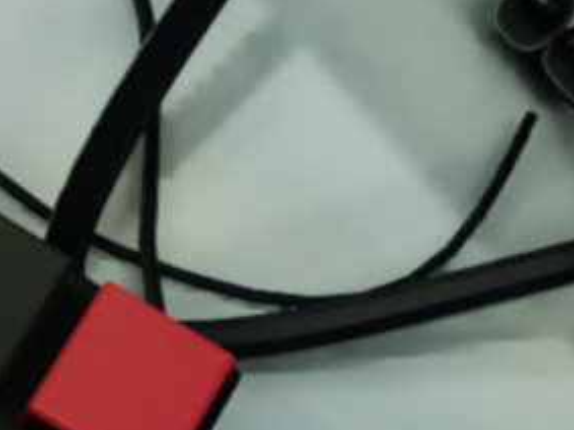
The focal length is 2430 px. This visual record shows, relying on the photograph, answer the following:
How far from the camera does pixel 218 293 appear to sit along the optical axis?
335mm

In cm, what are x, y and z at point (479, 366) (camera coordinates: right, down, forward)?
(2.7, 2.1, 34.4)

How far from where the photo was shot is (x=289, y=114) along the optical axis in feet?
1.159

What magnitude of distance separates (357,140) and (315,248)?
0.065 feet

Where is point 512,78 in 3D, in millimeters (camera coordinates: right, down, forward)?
(34, -21, 368)

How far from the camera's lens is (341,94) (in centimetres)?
35.8

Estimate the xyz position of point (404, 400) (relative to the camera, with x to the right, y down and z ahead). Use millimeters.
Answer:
(16, 26, 338)

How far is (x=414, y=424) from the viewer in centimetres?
33.6

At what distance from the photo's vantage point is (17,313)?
29.5 cm

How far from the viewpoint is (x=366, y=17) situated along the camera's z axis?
0.365 m

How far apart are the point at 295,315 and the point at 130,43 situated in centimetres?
4.9

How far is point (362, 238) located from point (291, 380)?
0.084 feet

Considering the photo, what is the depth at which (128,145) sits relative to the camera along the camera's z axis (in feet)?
1.038

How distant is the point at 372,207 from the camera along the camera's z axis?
350 millimetres

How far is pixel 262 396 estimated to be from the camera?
331 mm
